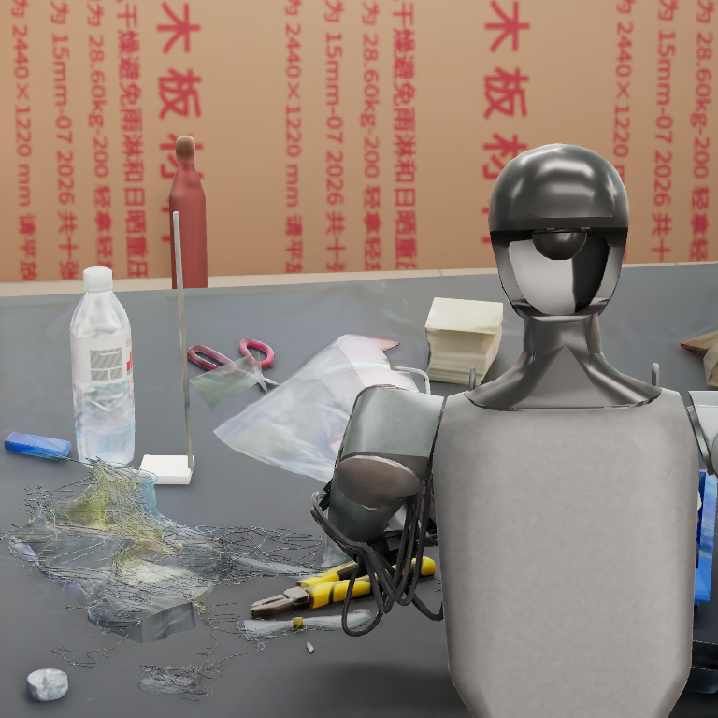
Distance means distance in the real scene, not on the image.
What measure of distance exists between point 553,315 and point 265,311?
114.1 cm

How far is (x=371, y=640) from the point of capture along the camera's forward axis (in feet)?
6.536

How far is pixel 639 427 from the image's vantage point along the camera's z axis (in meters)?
1.634

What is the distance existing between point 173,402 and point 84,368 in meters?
0.250

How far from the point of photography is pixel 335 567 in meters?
2.092

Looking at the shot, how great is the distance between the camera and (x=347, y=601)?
1888 mm

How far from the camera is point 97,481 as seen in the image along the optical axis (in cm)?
219.2

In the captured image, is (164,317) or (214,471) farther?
(164,317)

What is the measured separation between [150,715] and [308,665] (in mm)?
163

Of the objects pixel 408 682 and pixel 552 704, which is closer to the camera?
pixel 552 704

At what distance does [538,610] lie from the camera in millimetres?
1649

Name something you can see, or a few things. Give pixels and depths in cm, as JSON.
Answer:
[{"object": "clear water bottle", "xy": [111, 363], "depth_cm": 230.7}]

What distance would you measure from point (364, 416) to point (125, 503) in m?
0.547

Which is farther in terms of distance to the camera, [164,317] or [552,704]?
[164,317]

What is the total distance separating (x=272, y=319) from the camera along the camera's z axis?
281.5 centimetres

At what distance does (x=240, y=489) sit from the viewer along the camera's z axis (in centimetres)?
231.0

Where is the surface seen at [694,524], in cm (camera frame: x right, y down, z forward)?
(25.9, 12.8, 164.9)

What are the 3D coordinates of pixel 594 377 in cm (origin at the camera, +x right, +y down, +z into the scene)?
(18.1, 1.4, 164.6)
